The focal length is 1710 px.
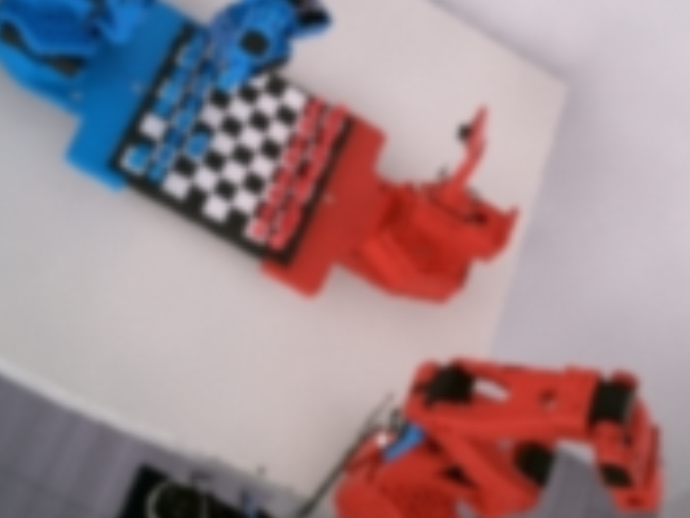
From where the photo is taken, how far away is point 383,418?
5.278 ft

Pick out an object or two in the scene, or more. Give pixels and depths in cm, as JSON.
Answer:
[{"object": "chess board", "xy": [274, 111], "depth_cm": 166.7}]

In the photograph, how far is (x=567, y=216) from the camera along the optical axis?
6.820 feet

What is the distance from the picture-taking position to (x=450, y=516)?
4.912 feet

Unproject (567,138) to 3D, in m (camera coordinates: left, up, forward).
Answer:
(-0.255, 0.139, 1.955)

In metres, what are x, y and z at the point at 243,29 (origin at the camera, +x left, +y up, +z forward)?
(0.085, 0.193, 1.433)

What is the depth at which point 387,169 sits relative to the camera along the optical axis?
1719 millimetres

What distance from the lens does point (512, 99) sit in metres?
1.821

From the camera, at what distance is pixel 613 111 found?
1.887 meters

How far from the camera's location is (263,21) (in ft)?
4.637

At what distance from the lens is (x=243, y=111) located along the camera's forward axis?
1.652 meters

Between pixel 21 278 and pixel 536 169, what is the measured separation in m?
0.572
